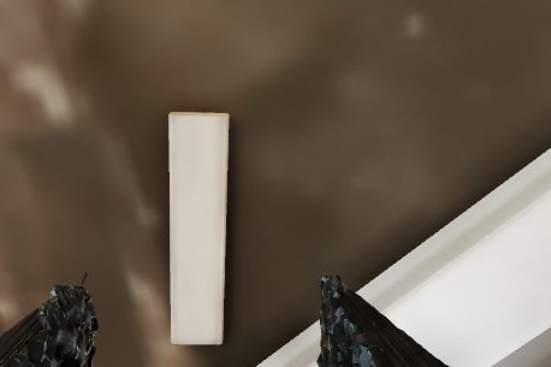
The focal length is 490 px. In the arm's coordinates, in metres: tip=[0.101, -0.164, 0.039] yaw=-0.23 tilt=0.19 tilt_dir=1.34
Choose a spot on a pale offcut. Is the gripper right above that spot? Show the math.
Pale offcut: at (191, 262)
Going straight down, the gripper lands at: (209, 203)
Gap right in the picture ≈ -0.006 m
Gap up in the picture ≈ -0.021 m
Picture right, in the arm's axes = (cos(yaw), sin(yaw)) = (cos(-0.23), sin(-0.23)) = (0.974, -0.228)
Picture up, in the arm's axes = (-sin(yaw), cos(yaw)) = (0.228, 0.974)
Move = gap right × picture right + gap up × picture up = -0.006 × (0.974, -0.228) + (-0.021) × (0.228, 0.974) = (-0.011, -0.019) m
Target = tip + move = (0.101, -0.164) + (-0.011, -0.019) = (0.090, -0.183) m
Distance to move = √((-0.011)² + (-0.019)²) = 0.022 m
Lined up (within 0.02 m)? 0.022 ≥ 0.02, so no
